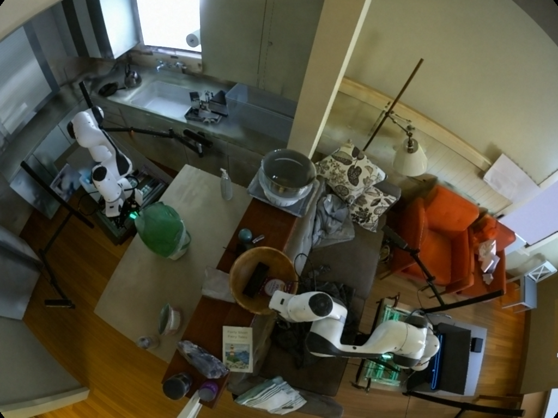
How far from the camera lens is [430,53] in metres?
1.04

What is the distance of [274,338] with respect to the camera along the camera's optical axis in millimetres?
1386

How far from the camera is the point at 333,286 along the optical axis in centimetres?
165.9

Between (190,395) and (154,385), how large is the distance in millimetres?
1273

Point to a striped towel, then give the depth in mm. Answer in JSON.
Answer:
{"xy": [270, 399], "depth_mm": 1034}

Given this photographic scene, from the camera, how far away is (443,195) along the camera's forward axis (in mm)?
1668

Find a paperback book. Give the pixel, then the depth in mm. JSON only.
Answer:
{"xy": [237, 352], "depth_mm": 851}

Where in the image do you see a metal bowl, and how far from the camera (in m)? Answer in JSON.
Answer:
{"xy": [288, 183], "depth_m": 1.228}

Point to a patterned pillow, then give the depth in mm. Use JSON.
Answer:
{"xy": [363, 210], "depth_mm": 1860}

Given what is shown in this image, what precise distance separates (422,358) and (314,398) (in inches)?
29.19

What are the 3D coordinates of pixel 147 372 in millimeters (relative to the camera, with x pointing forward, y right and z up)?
(1526, -1156, -1439)

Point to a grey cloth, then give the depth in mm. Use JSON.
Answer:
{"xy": [325, 230], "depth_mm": 1801}

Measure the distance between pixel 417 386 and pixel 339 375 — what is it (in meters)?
0.56

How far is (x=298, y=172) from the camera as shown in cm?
119.3

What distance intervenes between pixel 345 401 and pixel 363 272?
1.28 metres

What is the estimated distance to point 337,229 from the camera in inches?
72.42

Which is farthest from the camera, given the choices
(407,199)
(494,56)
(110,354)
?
(407,199)

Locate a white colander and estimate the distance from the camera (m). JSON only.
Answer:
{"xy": [271, 197], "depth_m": 1.113}

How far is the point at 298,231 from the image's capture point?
154.0 cm

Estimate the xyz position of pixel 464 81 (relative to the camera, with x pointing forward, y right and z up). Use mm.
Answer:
(1060, 1207, 834)

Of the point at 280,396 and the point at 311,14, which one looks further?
the point at 280,396

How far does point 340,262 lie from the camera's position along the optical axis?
1780mm

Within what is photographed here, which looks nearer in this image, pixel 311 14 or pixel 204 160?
pixel 311 14
